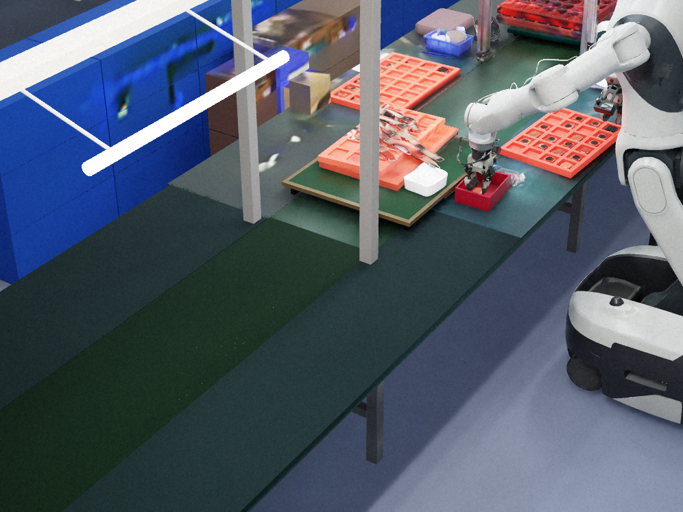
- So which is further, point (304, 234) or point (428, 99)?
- point (428, 99)
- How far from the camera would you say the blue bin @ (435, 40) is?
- approximately 4.86 m
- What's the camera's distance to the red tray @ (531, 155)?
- approximately 4.11 m
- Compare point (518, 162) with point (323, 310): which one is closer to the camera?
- point (323, 310)
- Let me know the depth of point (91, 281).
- approximately 3.52 m
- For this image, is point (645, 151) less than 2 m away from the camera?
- no
